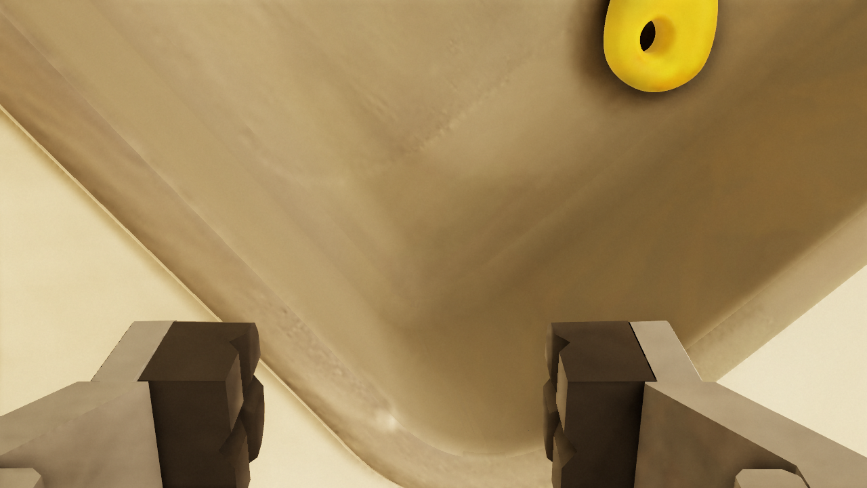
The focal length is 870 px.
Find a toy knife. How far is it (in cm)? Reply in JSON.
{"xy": [695, 27], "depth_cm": 21.2}
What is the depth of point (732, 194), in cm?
19.6
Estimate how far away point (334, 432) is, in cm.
16.8
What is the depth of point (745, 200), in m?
0.191
